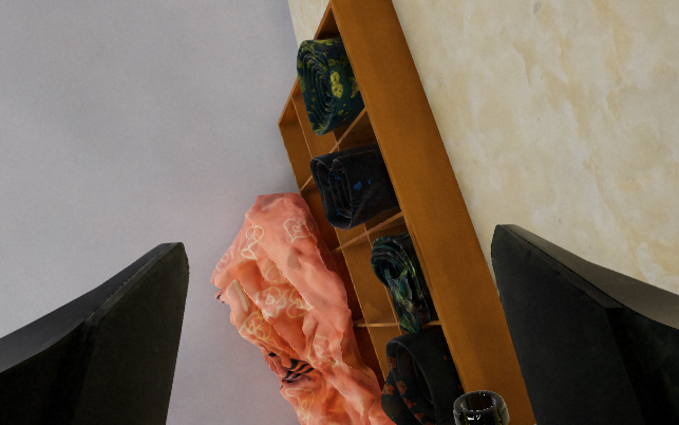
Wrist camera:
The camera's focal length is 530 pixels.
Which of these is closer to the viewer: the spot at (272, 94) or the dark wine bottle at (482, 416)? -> dark wine bottle at (482, 416)
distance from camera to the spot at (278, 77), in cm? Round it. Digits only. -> 68
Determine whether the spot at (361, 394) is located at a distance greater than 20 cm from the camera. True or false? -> True
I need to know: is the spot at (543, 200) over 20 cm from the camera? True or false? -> True
